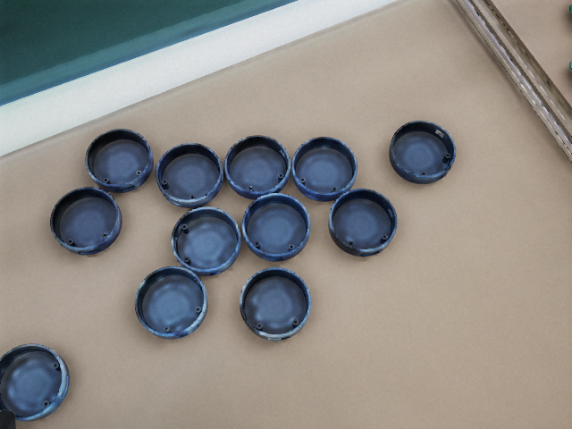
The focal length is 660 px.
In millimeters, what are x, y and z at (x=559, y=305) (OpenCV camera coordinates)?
(117, 39, 282)

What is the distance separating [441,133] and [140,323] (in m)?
0.165

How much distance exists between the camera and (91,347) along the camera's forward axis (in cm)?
27.4

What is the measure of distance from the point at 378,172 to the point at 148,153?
0.106 m

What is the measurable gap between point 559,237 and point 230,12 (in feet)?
0.665

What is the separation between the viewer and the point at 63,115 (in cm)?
32.2

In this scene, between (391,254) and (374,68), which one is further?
(374,68)

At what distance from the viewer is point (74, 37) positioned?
0.351 meters

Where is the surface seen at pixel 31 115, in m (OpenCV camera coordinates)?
(-0.125, -0.049, 0.322)

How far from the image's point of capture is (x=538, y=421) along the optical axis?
263 millimetres

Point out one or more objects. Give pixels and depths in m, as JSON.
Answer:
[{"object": "dark blue round housing", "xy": [115, 159], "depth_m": 0.306}]

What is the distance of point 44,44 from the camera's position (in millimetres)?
350

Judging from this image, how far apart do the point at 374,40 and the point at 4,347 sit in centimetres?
22.6

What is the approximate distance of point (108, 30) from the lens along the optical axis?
353 mm

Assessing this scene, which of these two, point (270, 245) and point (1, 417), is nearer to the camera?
point (1, 417)

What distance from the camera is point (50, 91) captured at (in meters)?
0.328

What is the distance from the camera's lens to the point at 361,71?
328mm

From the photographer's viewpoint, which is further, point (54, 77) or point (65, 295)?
point (54, 77)
